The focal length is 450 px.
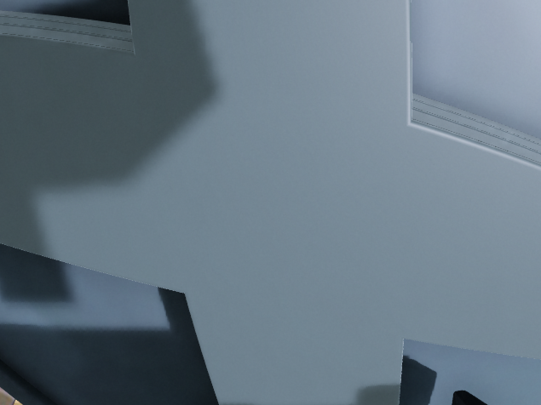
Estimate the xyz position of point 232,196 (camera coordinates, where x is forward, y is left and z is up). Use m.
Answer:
(0.057, 0.005, 0.001)

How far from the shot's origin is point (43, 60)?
2.03 inches

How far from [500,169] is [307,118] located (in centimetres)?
2.5

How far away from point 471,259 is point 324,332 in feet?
0.080

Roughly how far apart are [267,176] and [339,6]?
0.022 metres

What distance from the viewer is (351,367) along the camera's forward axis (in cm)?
6.8

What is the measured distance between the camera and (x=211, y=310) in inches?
2.57

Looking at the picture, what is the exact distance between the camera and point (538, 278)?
0.058 metres

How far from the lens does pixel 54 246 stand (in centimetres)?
6.3

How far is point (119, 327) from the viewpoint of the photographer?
107 mm

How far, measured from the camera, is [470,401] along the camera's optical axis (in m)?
0.087

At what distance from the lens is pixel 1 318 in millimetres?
112

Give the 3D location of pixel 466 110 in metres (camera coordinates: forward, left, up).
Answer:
(0.078, -0.036, 0.018)

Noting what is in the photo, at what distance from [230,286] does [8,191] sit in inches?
1.44

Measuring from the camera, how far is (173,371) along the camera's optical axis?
112mm

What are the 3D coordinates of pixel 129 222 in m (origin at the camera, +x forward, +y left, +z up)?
(0.060, 0.020, -0.003)

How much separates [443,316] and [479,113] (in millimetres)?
40

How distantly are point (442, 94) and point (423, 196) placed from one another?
3.2 centimetres
